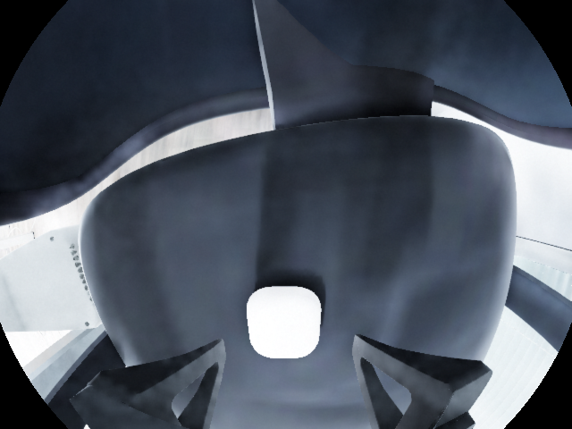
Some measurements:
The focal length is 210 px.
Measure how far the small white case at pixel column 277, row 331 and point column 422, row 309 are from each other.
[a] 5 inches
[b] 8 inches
[a] 5 inches
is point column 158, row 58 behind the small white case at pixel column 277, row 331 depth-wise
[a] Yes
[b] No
[b] No
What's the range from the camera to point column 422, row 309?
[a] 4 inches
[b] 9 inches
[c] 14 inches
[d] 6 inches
[d] 6 inches
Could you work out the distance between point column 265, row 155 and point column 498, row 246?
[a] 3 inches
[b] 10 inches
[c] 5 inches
[b] 10 inches
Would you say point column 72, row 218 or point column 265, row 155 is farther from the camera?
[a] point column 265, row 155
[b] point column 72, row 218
[b] point column 72, row 218
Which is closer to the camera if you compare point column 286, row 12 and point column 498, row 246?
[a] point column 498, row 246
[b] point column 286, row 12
[b] point column 286, row 12
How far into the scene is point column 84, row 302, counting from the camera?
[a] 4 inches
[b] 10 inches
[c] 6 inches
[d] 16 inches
[b] 10 inches
